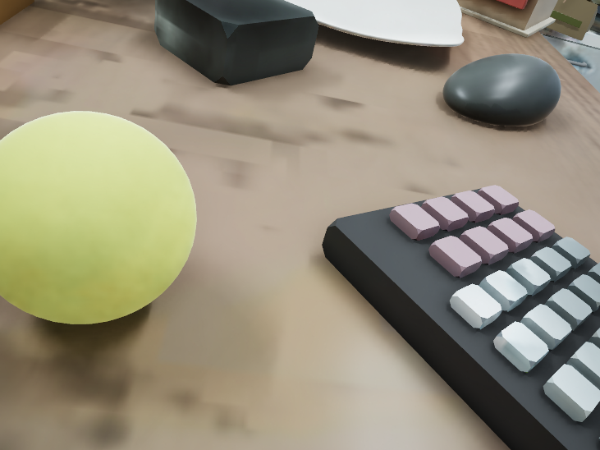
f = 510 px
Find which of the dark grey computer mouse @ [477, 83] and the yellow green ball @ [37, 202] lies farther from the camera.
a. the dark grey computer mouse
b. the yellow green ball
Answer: a
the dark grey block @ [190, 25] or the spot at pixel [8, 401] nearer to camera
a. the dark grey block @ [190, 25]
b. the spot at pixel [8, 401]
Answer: b
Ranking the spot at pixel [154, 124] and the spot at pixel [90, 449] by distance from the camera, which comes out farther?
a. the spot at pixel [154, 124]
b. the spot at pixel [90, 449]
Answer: a
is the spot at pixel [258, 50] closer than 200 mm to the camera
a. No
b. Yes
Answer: a
